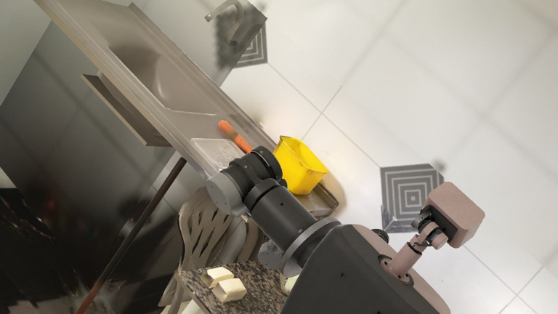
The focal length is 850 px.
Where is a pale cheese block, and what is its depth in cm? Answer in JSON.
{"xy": [225, 294], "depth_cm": 229.3}
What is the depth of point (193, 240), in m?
2.80
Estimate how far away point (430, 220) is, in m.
1.71
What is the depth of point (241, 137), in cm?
282.3
